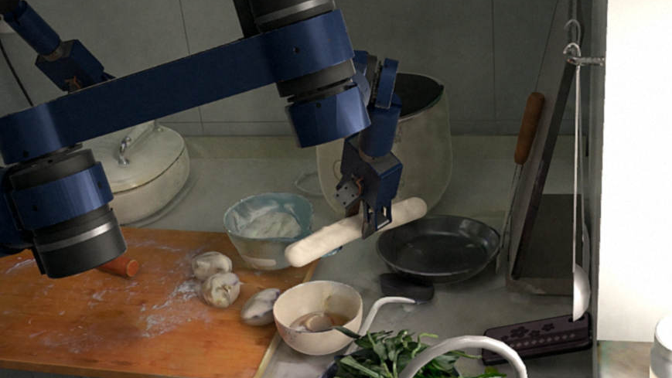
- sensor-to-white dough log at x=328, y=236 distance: 1.55 m
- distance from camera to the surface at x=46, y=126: 1.00 m
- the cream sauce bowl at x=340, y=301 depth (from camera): 1.64 m
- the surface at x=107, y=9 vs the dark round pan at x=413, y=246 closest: the dark round pan at x=413, y=246
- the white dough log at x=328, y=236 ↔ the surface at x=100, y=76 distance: 0.57 m
